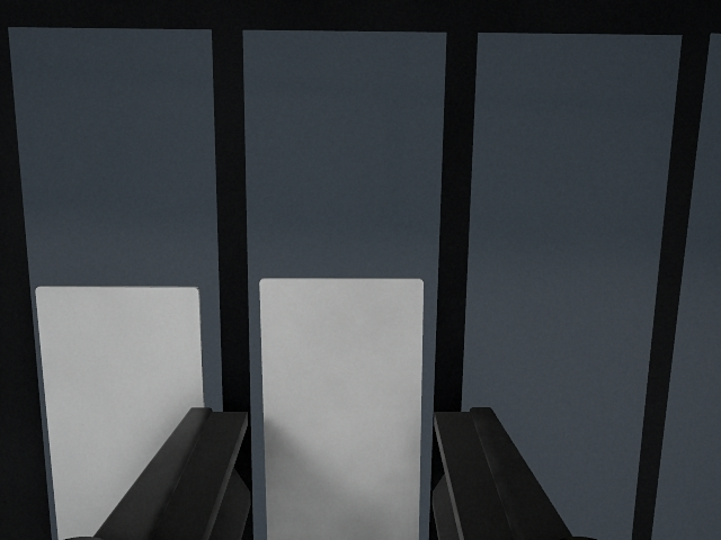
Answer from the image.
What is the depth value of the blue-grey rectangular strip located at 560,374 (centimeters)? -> 16.5 centimeters
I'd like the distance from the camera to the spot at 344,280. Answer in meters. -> 0.158 meters
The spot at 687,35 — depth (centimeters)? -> 15.2 centimeters
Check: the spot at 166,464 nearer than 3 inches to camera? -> no
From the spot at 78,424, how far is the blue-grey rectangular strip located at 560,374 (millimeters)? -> 105 millimeters
